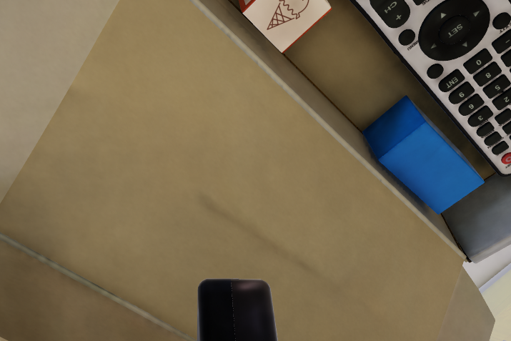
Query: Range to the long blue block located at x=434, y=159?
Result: 29.4 centimeters
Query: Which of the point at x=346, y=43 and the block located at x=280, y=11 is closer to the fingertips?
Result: the block located at x=280, y=11
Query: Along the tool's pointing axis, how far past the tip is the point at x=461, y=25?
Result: 18.2 centimeters
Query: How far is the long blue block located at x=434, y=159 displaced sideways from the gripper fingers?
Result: right 12.4 centimeters
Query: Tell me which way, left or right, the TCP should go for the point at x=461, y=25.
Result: right
